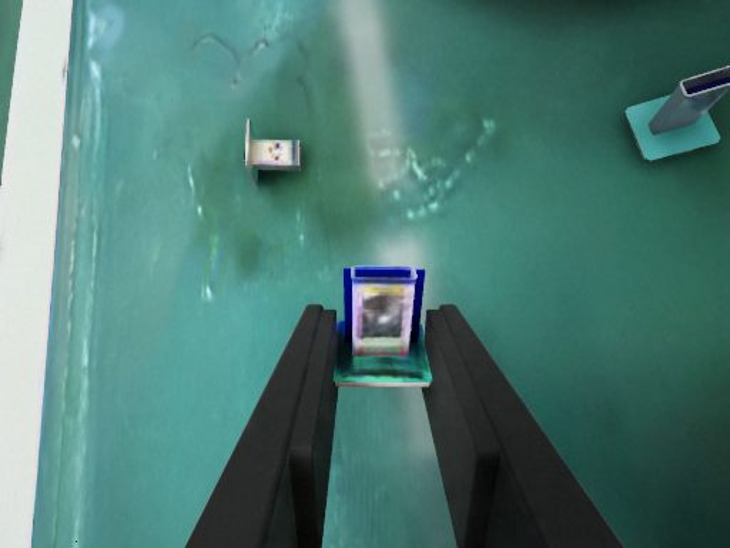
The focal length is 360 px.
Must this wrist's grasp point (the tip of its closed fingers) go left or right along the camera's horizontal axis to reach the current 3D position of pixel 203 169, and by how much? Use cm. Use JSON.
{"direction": "left", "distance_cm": 8.6}

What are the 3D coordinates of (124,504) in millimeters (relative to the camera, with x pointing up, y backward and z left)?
(-100, -154, 104)

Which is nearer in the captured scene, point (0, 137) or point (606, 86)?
point (606, 86)

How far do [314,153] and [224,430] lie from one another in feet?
0.416

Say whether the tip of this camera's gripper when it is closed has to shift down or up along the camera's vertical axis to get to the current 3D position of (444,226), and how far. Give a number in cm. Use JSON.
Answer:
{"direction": "up", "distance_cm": 3.7}

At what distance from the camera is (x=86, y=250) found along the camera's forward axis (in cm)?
18.8

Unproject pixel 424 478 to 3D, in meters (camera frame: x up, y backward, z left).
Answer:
(-0.071, -0.124, -0.021)

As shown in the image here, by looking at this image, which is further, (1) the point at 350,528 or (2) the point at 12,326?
(2) the point at 12,326

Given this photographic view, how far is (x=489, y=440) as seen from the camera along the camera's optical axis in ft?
0.153

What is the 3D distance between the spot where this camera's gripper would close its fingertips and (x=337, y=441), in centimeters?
6.7

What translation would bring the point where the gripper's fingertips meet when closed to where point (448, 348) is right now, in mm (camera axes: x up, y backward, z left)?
(4, 20, -12)

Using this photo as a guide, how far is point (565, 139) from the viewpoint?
13.4 centimetres

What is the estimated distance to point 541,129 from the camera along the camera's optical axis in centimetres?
13.8

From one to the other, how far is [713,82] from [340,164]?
0.126 metres

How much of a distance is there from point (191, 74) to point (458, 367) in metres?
0.216

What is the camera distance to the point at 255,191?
16.9 cm

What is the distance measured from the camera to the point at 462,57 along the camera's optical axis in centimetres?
15.3

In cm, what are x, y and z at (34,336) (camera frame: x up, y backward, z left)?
(-3.2, -18.3, 17.0)

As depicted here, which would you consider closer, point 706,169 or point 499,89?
point 706,169

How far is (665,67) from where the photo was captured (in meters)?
0.130

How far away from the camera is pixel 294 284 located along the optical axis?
15.3 cm

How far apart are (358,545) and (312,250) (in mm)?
112

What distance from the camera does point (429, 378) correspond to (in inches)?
2.96

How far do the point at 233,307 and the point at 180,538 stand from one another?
0.311 ft

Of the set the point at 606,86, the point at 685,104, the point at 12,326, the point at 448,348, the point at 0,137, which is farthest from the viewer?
the point at 0,137

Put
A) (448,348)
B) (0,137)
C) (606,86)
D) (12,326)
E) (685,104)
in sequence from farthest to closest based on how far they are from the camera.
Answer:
1. (0,137)
2. (12,326)
3. (606,86)
4. (685,104)
5. (448,348)

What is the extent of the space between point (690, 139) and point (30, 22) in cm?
38.4
